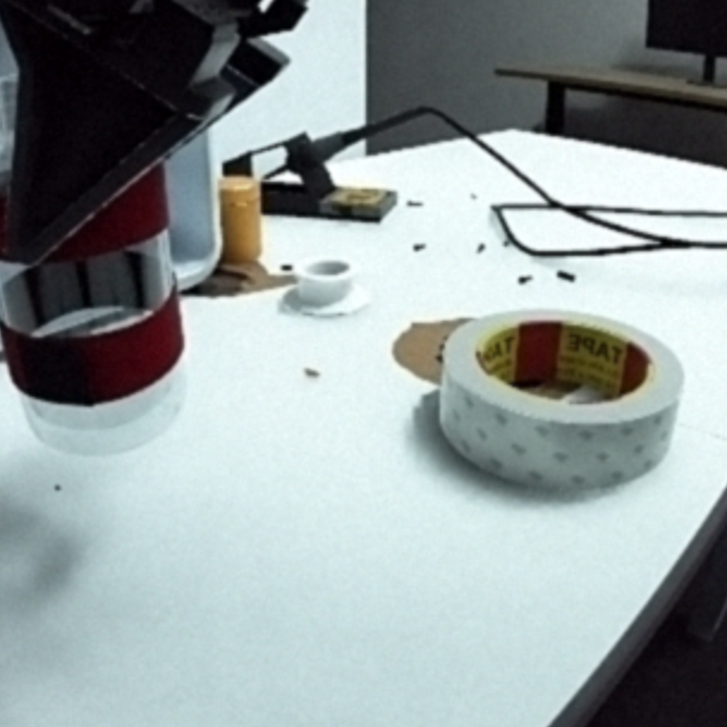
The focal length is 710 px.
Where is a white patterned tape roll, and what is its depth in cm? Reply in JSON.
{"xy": [553, 438], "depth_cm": 27.4}
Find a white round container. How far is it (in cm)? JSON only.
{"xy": [333, 283], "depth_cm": 44.6}
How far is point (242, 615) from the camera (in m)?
0.220
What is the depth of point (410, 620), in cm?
21.9
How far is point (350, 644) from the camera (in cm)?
21.0
